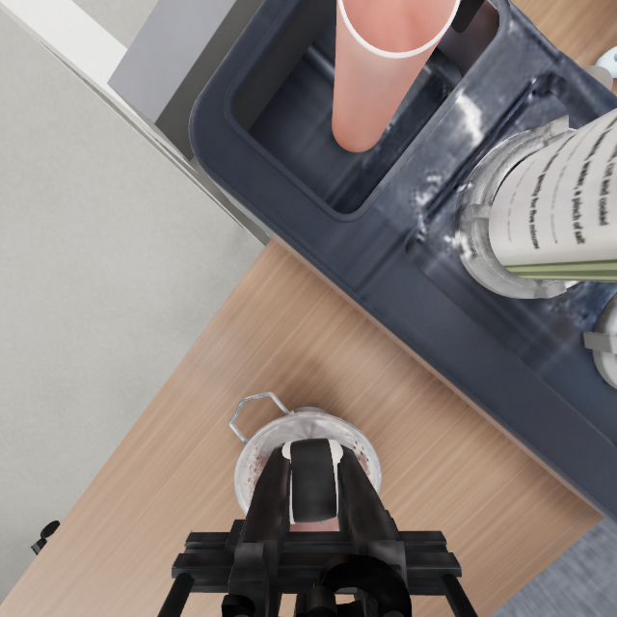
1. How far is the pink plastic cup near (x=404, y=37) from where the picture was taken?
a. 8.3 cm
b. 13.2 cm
a
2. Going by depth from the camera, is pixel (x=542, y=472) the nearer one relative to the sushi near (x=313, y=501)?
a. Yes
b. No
b
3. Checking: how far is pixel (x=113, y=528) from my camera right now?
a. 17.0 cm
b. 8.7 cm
a
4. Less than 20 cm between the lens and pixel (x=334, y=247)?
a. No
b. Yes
b
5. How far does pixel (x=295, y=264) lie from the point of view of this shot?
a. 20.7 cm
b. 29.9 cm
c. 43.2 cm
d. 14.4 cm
d
